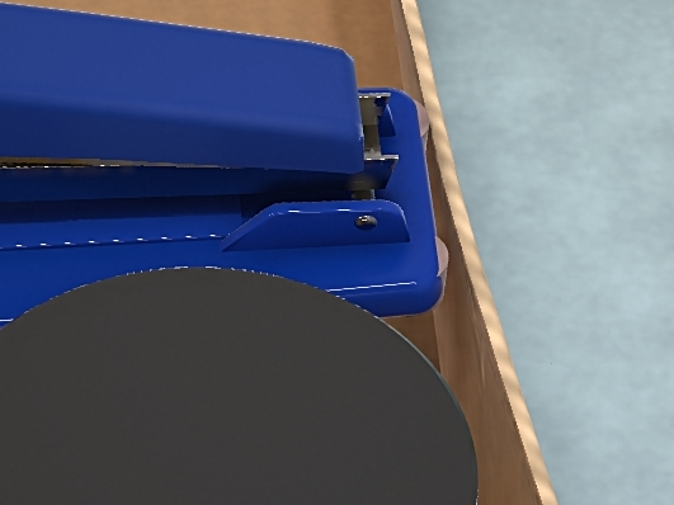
From the look of it, point 350,495 is 0.662 m from the camera.
Seen from the camera, point 136,154 lies at a depth of 0.731 m.
A straight line from point 136,154 to point 455,418 would be 0.088 m long.
